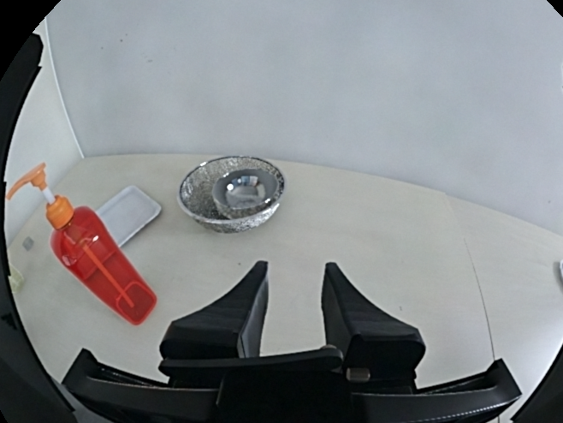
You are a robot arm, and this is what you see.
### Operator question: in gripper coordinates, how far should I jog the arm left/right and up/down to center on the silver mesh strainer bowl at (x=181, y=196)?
0.228 m left, 0.037 m down

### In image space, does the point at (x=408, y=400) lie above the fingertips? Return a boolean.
False

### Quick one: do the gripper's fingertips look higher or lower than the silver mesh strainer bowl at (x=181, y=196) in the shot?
Lower

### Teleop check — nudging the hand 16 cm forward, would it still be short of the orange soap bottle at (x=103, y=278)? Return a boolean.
False

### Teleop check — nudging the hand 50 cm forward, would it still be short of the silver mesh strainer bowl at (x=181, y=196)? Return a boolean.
False

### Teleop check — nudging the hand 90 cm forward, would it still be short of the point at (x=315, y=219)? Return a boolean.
False

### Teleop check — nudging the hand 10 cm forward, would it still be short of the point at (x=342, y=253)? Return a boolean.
True

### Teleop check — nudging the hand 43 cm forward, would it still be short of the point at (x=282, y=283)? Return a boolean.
False

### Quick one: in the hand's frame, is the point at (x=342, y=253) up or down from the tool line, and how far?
0.151 m down

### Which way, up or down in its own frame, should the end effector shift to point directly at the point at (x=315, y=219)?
Down

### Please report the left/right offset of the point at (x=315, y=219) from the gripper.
0.034 m right

